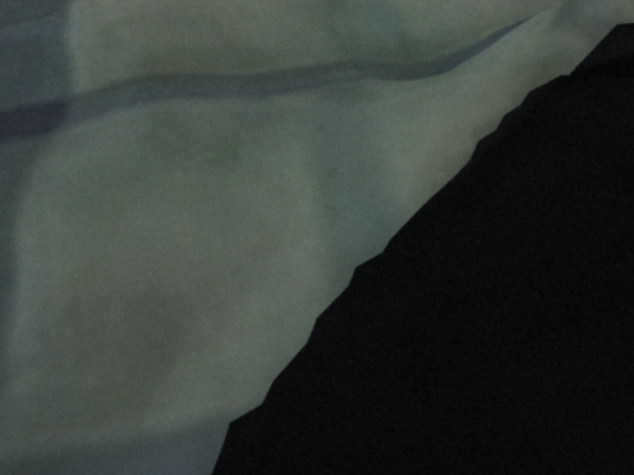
Measured from the camera, pixel (124, 356) sits behind pixel (583, 469) by 82 mm.
A straight line from pixel (270, 116) to pixel (509, 55) would be 47 mm long.
Pixel (509, 55) sits 165 mm from the camera.
The z-distance from the camera to pixel (520, 250) is 96 mm.
Pixel (223, 355) appears at a camera distance of 146 mm.
